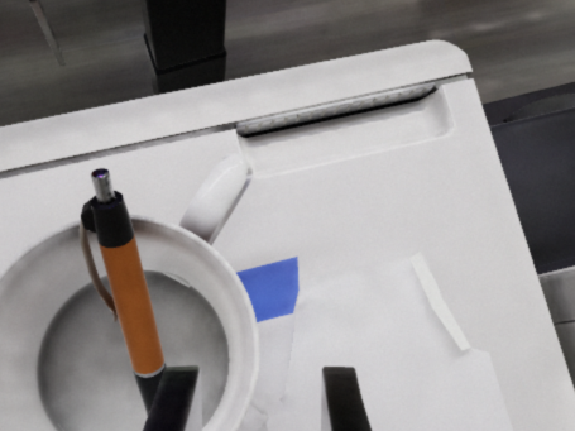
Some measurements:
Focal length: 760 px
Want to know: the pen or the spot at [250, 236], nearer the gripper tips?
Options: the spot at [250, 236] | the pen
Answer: the pen
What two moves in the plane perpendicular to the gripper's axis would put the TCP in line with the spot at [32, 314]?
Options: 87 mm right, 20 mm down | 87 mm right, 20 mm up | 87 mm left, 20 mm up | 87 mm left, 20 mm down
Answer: 87 mm left, 20 mm down
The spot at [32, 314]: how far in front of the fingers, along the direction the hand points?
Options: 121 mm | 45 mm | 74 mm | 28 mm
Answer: 121 mm
